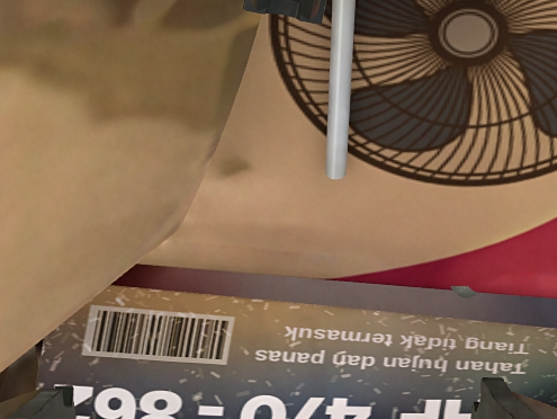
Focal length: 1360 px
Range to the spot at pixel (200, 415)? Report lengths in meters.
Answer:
0.44 meters.
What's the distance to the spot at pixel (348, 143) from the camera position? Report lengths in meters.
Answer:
Somewhere near 0.48 meters.
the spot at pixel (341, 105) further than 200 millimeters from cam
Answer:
Yes
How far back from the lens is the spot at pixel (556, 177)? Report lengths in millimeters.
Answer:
Its depth is about 476 millimeters.
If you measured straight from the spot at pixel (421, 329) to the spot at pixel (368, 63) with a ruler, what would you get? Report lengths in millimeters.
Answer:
93 millimeters or so.
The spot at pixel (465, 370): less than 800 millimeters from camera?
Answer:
Yes
